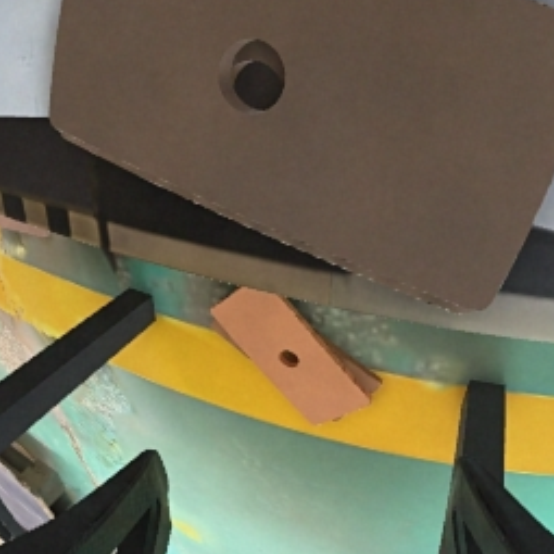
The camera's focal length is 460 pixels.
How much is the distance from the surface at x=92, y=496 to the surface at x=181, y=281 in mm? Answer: ~509 mm
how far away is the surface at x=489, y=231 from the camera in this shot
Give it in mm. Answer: ~130 mm
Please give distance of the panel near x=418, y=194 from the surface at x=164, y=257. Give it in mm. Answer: ~133 mm
